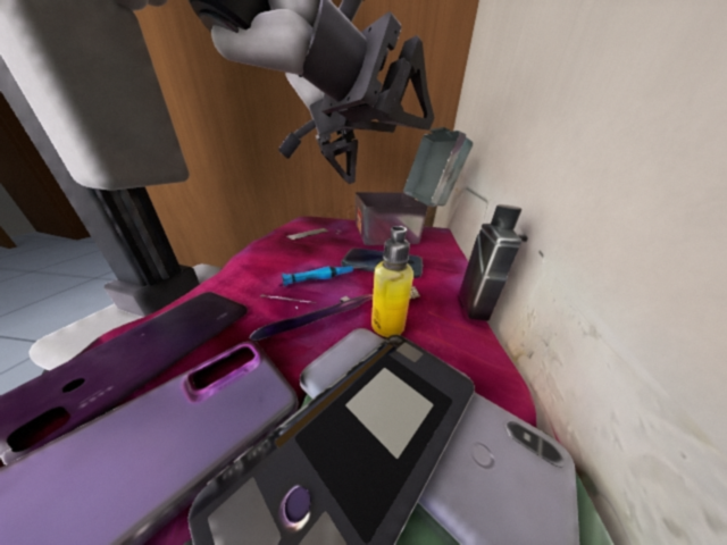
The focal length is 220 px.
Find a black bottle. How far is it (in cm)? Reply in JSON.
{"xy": [491, 248], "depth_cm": 20.6}
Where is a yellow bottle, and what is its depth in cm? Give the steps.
Position in the image: (385, 313)
Endpoints: (372, 297), (408, 301)
Size in the image = √((408 − 372)² + (301 − 297)²) = 36 px
True size ≈ 3.3 cm
Depth = focal length × true size ÷ size in the image = 220 × 3.3 ÷ 36 = 20.2 cm
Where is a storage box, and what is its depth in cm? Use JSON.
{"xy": [435, 154], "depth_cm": 45.0}
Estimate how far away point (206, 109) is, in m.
0.69
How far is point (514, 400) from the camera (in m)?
0.16
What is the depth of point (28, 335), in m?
0.77
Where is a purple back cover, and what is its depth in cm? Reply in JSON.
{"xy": [141, 358], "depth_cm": 17.8}
